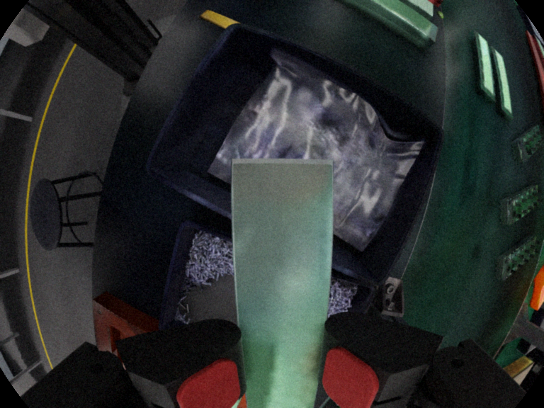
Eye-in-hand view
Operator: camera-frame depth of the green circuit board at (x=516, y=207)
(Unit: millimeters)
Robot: 204 mm
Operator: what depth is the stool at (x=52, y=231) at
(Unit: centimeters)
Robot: 55.4 cm
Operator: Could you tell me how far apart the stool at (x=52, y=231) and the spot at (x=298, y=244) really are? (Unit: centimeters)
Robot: 100.6 cm
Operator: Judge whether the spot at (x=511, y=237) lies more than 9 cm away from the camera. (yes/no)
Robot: yes
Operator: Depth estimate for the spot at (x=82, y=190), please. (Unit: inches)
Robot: 39.9 in
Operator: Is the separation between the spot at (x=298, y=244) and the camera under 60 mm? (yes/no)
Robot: no
